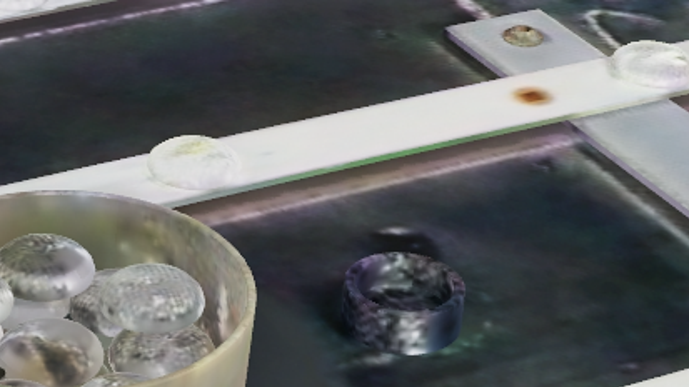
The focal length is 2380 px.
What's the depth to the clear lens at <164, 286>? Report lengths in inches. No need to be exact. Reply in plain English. Measured from the camera, the clear lens at <164, 286> is 14 inches away.
